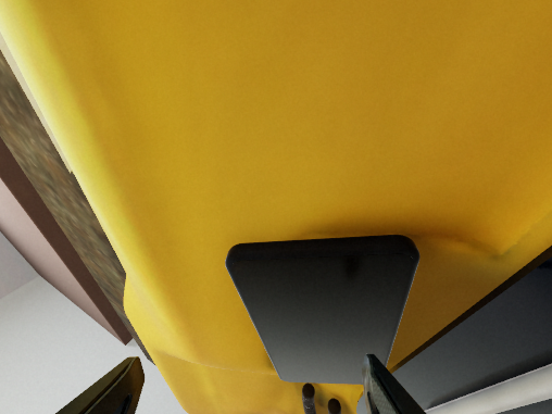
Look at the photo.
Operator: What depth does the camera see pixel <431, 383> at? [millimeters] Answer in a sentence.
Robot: Judging by eye, pixel <431, 383> is 152 millimeters from the camera.
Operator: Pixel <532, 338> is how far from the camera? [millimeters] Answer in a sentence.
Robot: The picture puts pixel <532, 338> at a depth of 101 millimeters.
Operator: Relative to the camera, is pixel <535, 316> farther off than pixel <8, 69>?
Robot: no
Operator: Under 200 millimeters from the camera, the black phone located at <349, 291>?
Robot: yes
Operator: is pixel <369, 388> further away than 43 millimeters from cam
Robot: yes
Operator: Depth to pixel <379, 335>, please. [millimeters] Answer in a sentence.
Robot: The depth at pixel <379, 335> is 129 millimeters.
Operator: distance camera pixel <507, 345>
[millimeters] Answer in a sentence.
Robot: From the viewpoint of this photo, pixel <507, 345> is 109 millimeters away.
